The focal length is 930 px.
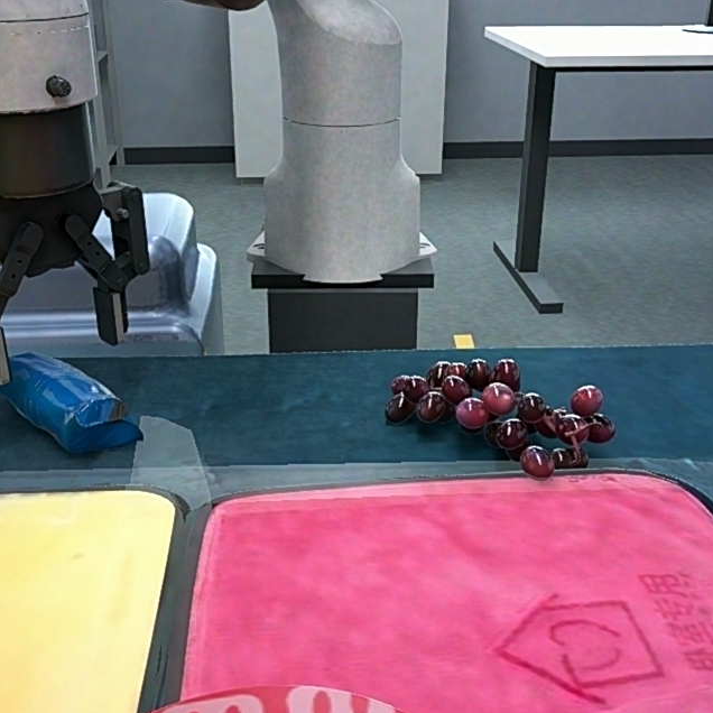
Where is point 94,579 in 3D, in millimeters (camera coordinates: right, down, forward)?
(-133, 113, 476)

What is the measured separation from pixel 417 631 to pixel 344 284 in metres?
0.476

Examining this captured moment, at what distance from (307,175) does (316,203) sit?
0.026 metres

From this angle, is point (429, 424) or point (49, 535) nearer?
point (49, 535)

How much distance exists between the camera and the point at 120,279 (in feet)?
1.999

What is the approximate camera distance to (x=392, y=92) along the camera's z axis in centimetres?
82.7

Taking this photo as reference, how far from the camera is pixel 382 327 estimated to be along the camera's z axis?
87.9cm

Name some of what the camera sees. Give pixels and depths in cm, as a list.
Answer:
- blue snack bar [45, 387]: 60.0 cm

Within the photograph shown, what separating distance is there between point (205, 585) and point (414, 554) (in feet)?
0.357

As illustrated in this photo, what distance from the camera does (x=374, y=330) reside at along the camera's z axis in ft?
2.887

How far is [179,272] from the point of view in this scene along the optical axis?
0.921 metres

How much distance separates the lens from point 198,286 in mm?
1002

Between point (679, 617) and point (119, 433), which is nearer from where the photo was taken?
point (679, 617)

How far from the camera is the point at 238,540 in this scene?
0.503m

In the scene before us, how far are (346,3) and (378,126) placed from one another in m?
0.105

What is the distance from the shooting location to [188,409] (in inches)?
25.62

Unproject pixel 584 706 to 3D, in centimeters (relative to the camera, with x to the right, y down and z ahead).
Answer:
(9.7, 14.9, 39.7)

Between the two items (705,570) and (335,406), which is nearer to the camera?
(705,570)
